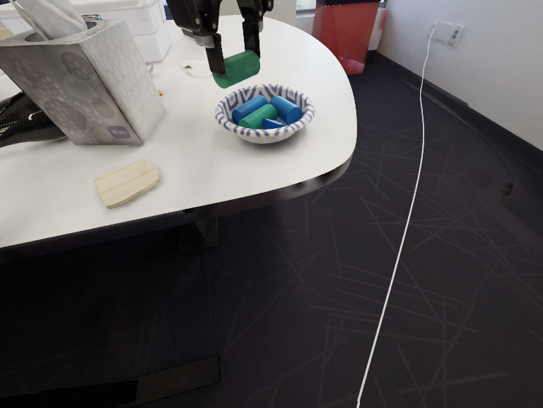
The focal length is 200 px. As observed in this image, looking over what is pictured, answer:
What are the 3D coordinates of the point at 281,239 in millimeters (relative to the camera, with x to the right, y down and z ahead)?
(53, 181, 1045)

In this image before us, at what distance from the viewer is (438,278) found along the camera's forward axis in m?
0.897

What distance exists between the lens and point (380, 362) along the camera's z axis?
726 millimetres

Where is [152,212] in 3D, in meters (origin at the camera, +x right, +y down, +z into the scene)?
(-0.138, 0.010, 0.235)

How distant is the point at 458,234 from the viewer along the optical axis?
1.022 m

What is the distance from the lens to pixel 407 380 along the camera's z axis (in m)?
0.694

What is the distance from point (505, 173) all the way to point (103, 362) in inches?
90.68

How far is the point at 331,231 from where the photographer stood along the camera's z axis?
1060 millimetres

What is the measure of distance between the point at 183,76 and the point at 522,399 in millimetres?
1400

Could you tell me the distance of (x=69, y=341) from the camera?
2.632 feet

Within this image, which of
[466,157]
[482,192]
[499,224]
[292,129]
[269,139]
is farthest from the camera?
[466,157]

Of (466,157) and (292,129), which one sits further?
(466,157)

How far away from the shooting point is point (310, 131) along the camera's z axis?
324mm

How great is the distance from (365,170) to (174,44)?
46.92 inches

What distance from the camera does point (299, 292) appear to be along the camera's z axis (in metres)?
0.881

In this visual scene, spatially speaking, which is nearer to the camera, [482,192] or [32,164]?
[32,164]

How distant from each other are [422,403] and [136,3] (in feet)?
4.465

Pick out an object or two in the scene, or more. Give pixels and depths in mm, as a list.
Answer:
- grey tissue box [93,73]: 239 mm
- green toy block [234,64]: 243 mm
